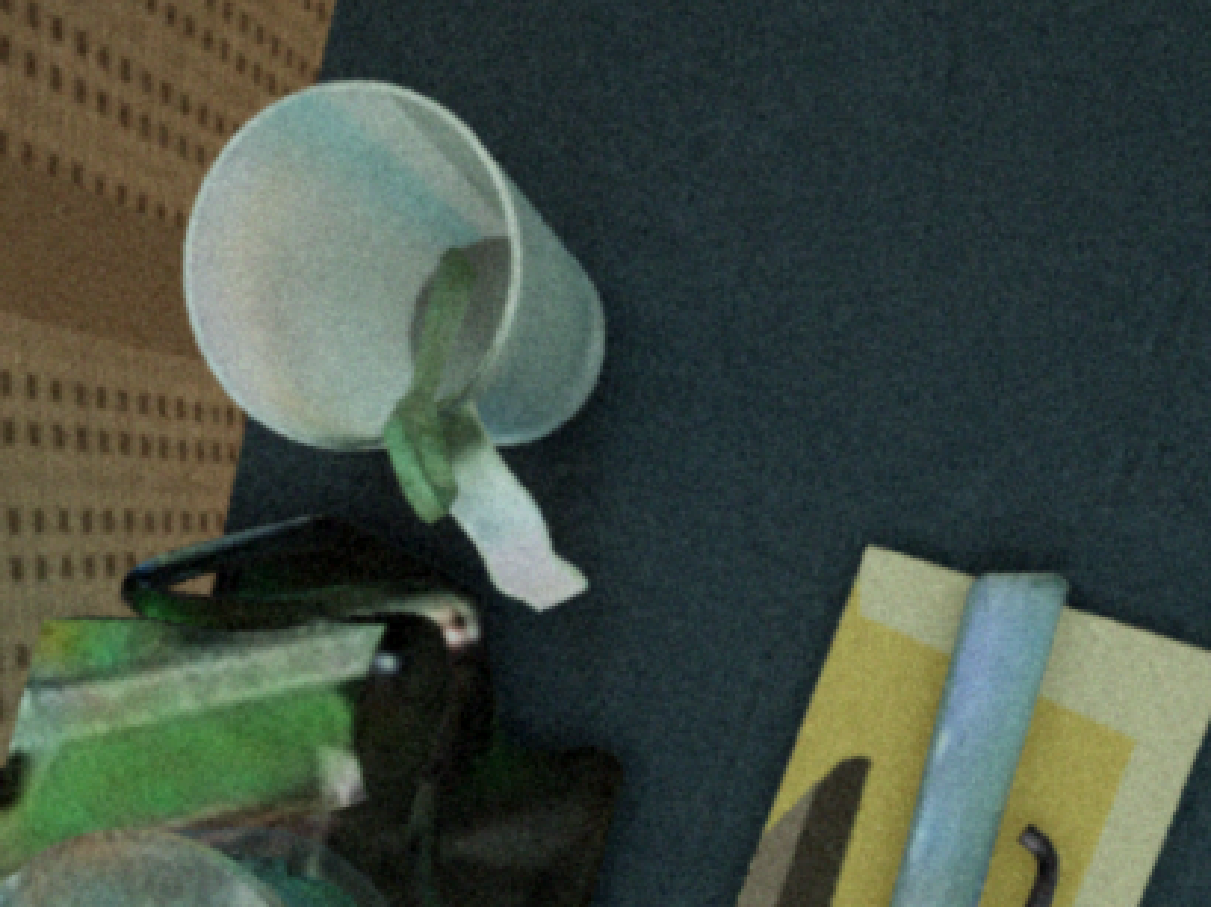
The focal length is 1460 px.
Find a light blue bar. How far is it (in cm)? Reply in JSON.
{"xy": [970, 772], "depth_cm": 37.4}
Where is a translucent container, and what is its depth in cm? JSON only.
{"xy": [267, 302], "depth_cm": 34.4}
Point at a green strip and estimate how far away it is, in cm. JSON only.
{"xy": [420, 432], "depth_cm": 29.1}
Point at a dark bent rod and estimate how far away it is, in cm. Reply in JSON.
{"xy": [1047, 861], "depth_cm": 37.5}
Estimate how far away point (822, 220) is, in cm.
38.5
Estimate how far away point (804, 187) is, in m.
0.39
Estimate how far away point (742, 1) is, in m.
0.39
